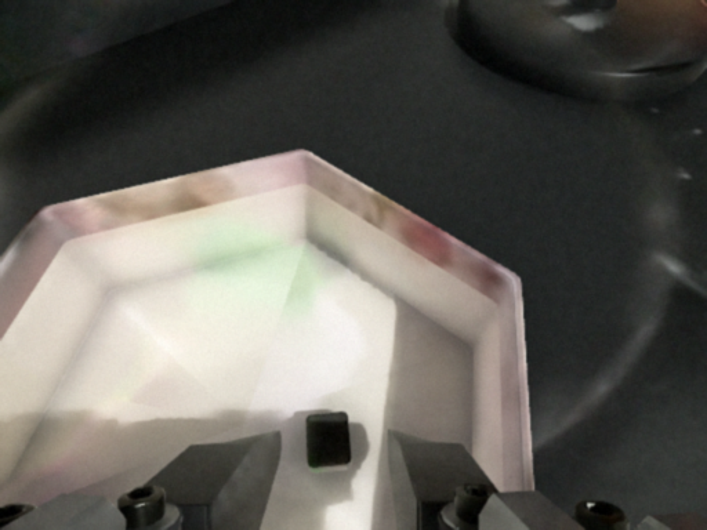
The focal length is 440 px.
Q1. between the spot at (475,282) and the spot at (232,325) which is further from camera
A1. I think the spot at (232,325).

Q2. between the spot at (220,512) and the spot at (391,282) which is further from camera
A2. I think the spot at (391,282).

Q3. between the spot at (148,483) and the spot at (454,260) which is further from camera
A3. I think the spot at (454,260).

